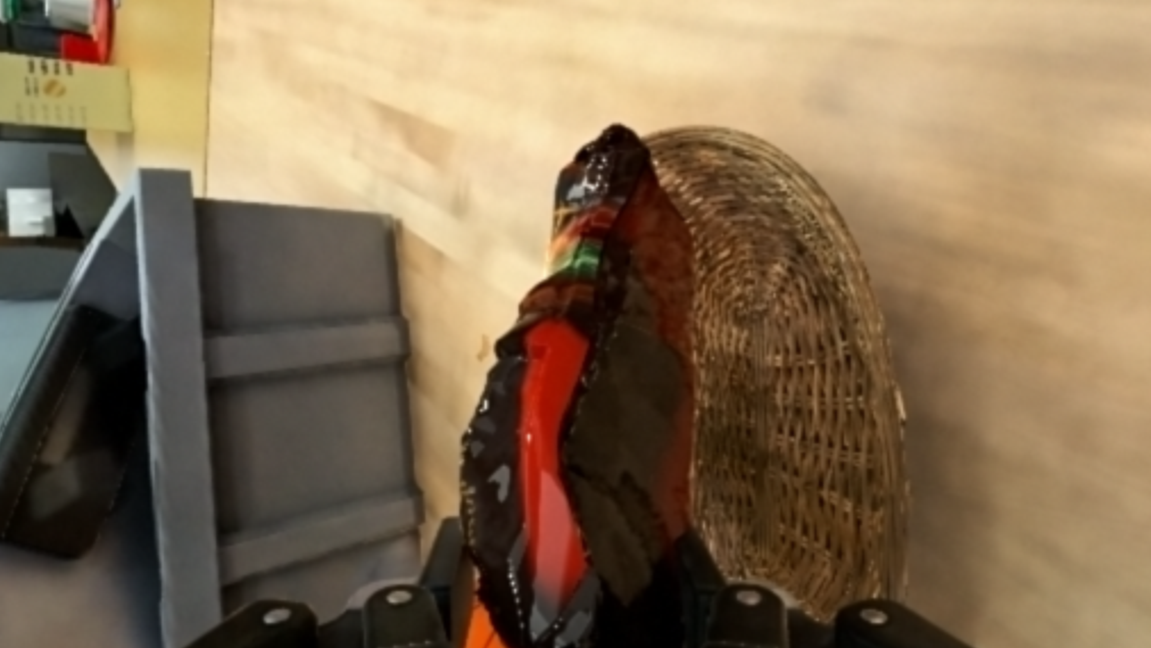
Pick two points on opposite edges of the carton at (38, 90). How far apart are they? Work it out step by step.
Actual size ≈ 13.6 cm
Edge pixels: (36, 124), (41, 56)
Size in the image = sqrt((41 - 36)^2 + (124 - 56)^2) = 68 px
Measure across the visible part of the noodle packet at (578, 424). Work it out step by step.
Actual size ≈ 5.1 cm
Edge pixels: (471, 421), (693, 428)
Size in the image = sqrt((693 - 471)^2 + (428 - 421)^2) = 222 px
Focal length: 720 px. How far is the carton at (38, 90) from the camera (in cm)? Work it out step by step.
Distance = focal length * actual size / size in the image = 720 * 13.6 / 68 = 144.0 cm
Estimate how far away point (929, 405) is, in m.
0.231
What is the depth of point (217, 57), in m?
0.926
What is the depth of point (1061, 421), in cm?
20.2
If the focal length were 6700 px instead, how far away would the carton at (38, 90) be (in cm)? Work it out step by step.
Distance = focal length * actual size / size in the image = 6700 * 13.6 / 68 = 1340.0 cm
